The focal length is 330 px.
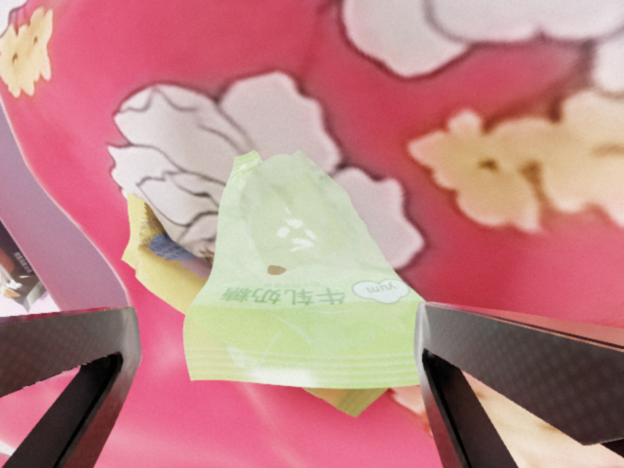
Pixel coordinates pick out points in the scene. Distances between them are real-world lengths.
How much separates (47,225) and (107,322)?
12.2 cm

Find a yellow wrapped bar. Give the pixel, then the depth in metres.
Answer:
(150, 248), 0.116 metres

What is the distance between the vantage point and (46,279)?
144 millimetres

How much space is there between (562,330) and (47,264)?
181 mm

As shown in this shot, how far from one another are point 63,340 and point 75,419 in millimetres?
18

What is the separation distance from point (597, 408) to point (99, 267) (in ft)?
0.624

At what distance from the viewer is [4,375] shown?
0.042m

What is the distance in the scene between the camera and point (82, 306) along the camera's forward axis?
155 millimetres

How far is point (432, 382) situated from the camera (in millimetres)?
64

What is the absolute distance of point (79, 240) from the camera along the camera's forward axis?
0.527 ft

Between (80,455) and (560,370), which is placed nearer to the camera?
(560,370)

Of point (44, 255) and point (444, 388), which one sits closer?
point (444, 388)

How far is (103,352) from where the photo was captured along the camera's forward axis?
0.199ft

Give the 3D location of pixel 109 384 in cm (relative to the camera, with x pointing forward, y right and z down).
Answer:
(6.4, -3.9, 2.9)

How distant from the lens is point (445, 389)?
6.3 centimetres

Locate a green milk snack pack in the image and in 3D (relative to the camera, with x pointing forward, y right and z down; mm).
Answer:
[349,322], at (99, 11, 26)

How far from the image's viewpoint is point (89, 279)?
6.32 inches

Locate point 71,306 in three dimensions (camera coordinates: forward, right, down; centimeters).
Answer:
(15.1, -10.9, 3.3)

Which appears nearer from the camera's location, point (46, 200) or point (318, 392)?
point (318, 392)
